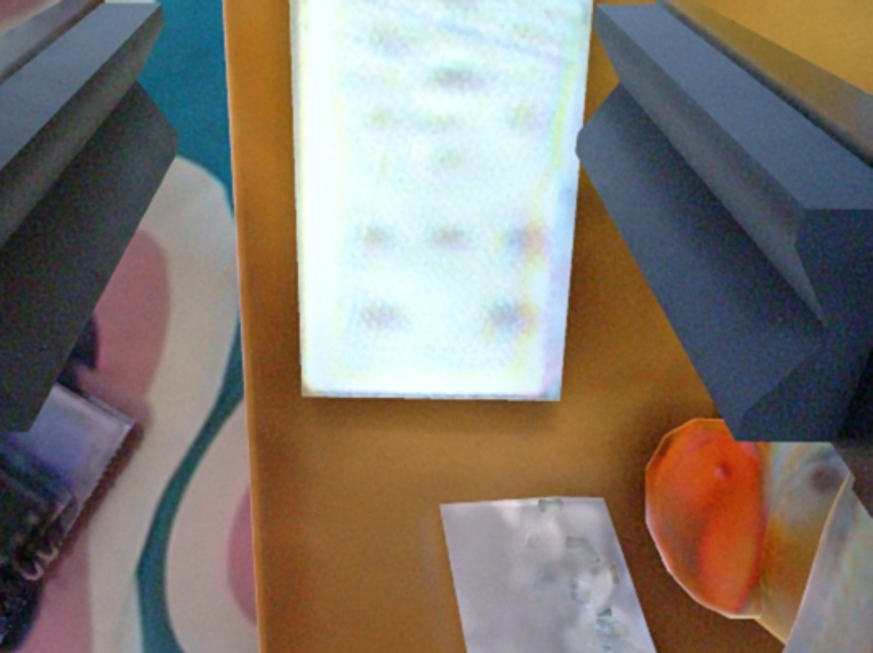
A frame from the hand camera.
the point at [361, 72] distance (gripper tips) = 1 cm
